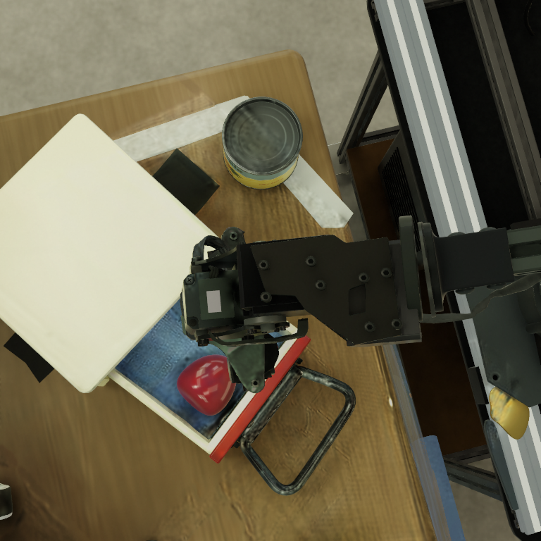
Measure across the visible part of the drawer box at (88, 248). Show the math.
True size ≈ 15.1 cm
Edges: (9, 180), (164, 314)
Size in pixels = √((164 − 9)² + (314 − 180)²) = 205 px
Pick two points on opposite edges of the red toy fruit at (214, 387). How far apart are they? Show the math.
True size ≈ 4.1 cm
Edges: (190, 363), (228, 401)
Size in pixels = √((228 − 190)² + (401 − 363)²) = 54 px
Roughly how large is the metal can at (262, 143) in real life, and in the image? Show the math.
True size ≈ 7.9 cm
Edges: (262, 96), (262, 189)
Size in pixels = 189 − 96 = 93 px
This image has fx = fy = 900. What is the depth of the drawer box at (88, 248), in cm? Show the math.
Depth = focal length × true size / size in pixels = 900 × 15.1 / 205 = 66.3 cm
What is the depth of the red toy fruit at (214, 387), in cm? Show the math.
Depth = focal length × true size / size in pixels = 900 × 4.1 / 54 = 68.3 cm
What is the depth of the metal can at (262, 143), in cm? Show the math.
Depth = focal length × true size / size in pixels = 900 × 7.9 / 93 = 76.5 cm
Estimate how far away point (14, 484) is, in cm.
72.7
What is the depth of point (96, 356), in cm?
64.3
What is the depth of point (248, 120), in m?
0.72
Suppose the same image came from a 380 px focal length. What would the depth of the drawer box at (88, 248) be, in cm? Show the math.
Depth = focal length × true size / size in pixels = 380 × 15.1 / 205 = 28.0 cm
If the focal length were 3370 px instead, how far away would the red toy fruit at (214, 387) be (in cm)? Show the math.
Depth = focal length × true size / size in pixels = 3370 × 4.1 / 54 = 255.9 cm
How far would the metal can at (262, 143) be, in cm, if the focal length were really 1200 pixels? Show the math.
Depth = focal length × true size / size in pixels = 1200 × 7.9 / 93 = 101.9 cm
